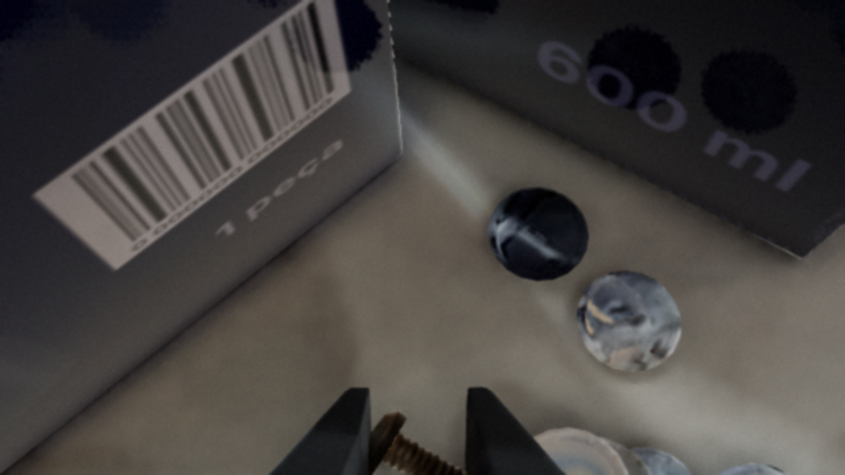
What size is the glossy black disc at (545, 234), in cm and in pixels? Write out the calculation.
True size ≈ 2.0 cm
Edge pixels: (488, 234), (588, 234)
Size in the image = 588 − 488 = 100 px
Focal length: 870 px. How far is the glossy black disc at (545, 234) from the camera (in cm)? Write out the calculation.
Distance = focal length × true size ÷ size in the image = 870 × 2.0 ÷ 100 = 17.4 cm
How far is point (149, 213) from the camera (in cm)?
13.2
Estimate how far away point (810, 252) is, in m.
0.173
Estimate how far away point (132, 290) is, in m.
0.146
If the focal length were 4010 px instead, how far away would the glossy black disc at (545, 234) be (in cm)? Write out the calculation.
Distance = focal length × true size ÷ size in the image = 4010 × 2.0 ÷ 100 = 80.2 cm
